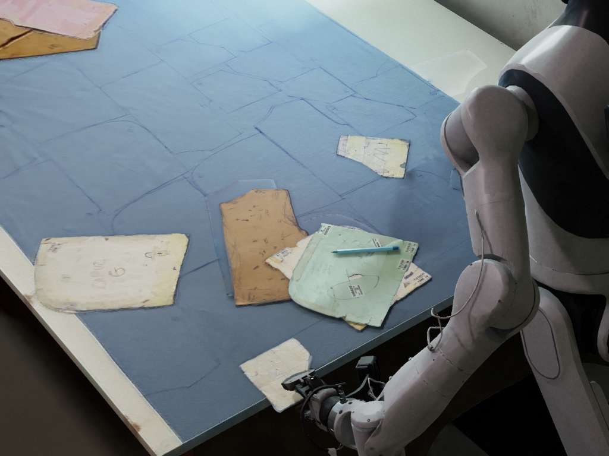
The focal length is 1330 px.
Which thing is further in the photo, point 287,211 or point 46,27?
point 46,27

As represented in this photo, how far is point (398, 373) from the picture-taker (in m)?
2.160

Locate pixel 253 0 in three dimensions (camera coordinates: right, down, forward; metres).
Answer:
(-0.133, -0.596, 3.464)

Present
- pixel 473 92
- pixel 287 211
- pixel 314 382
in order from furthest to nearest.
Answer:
pixel 287 211
pixel 314 382
pixel 473 92

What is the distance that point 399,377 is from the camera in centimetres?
214.3

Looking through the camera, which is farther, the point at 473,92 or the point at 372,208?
the point at 372,208

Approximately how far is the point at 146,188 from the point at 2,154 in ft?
1.177

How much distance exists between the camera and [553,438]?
9.870 ft

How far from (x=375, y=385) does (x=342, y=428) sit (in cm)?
14.5

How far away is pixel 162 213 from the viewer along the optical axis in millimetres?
2797

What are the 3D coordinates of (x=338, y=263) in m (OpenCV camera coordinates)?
(0.068, 0.071, 2.653)

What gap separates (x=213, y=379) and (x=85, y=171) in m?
0.707

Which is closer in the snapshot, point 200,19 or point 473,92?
point 473,92

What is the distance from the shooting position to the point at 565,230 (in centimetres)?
234.6

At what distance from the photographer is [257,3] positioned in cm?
345.2

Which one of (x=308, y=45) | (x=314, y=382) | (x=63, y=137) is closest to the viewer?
(x=314, y=382)

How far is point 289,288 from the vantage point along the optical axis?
2.596 m

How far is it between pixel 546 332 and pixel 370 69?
97.7cm

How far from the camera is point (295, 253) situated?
8.793 ft

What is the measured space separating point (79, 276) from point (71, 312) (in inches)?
4.05

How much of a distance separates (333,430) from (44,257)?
789 mm

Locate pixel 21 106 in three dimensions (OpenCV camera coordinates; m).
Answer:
(-0.664, -0.286, 3.113)

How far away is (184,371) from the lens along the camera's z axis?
2.442m
